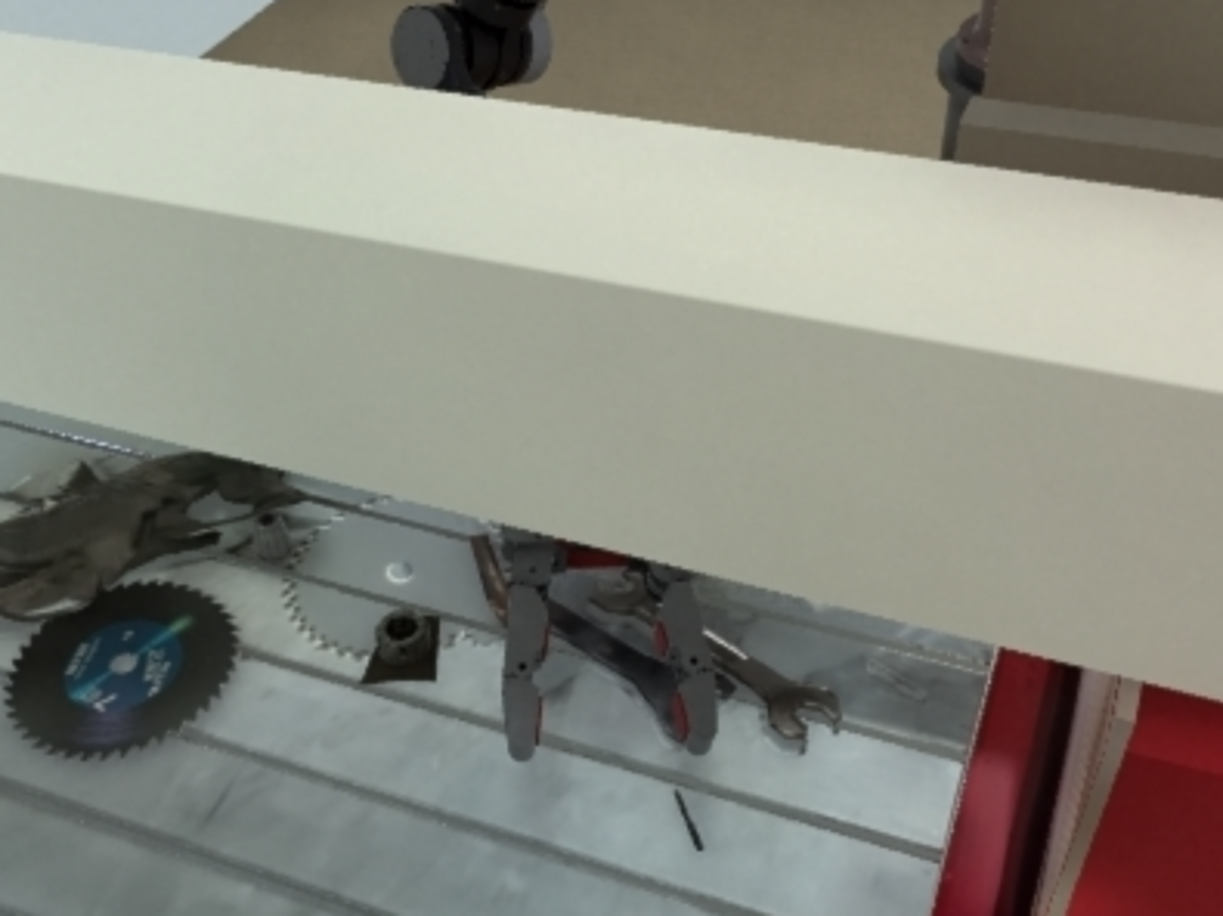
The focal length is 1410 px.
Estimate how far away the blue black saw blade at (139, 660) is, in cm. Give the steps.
Actual size ≈ 18.8 cm
Edges: (16, 729), (229, 612)
Size in the image = sqrt((229 - 16)^2 + (729 - 612)^2) = 243 px
Distance = focal length * actual size / size in the image = 1410 * 18.8 / 243 = 109.1 cm
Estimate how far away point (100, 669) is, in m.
1.14
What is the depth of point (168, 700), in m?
1.11
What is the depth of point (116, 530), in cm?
121.0
